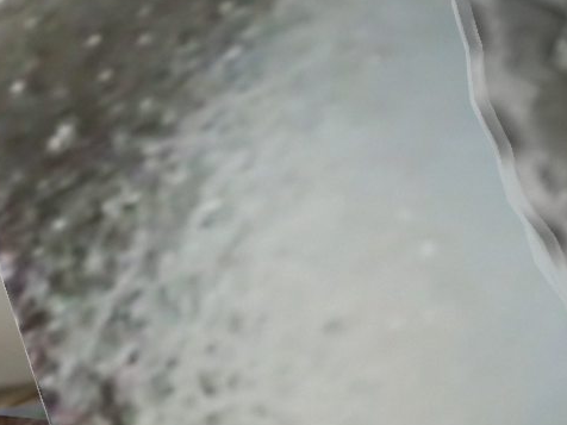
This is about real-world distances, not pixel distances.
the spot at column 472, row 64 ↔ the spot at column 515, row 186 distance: 2.1 cm
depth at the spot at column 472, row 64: 33.7 cm
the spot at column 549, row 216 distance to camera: 32.7 cm
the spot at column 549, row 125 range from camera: 33.6 cm
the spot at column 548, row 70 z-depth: 34.1 cm
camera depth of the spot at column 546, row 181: 33.1 cm
